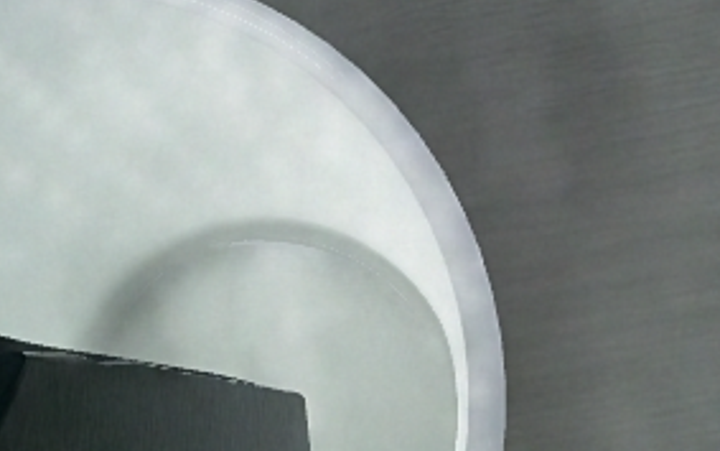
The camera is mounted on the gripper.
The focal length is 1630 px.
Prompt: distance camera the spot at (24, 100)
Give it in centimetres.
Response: 18.4 cm

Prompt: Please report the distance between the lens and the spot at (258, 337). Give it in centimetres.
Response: 25.8 cm

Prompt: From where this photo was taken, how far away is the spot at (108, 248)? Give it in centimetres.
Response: 24.2 cm

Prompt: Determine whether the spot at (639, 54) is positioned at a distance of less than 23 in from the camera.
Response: yes

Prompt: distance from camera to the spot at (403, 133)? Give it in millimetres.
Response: 151 mm

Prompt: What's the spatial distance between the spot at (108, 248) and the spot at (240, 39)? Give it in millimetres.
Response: 90 mm

